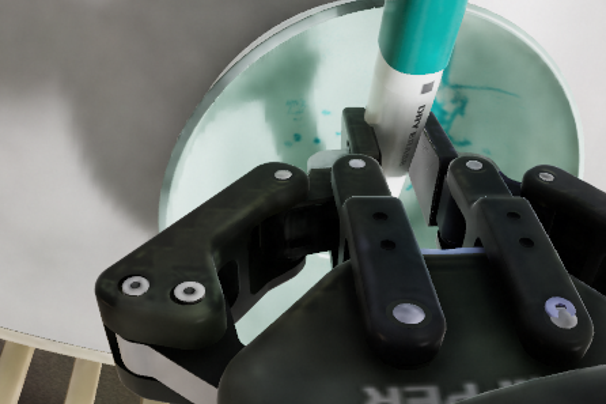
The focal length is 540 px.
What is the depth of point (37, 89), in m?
0.22
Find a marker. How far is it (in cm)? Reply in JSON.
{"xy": [398, 99], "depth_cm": 13.7}
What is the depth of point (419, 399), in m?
0.07
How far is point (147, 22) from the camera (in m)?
0.21
